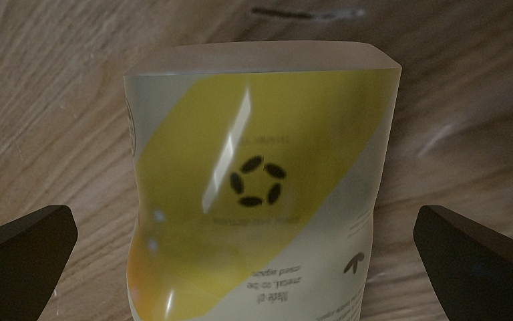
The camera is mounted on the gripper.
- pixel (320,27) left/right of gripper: right
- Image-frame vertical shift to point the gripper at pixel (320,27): up
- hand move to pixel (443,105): 6.4 centimeters right, 2.1 centimeters up, 3.4 centimeters forward
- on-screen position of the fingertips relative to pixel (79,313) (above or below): above
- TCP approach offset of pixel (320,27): 4.9 centimeters
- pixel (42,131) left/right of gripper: left
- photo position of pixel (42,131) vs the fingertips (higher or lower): higher
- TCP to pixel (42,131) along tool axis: 8.5 centimeters
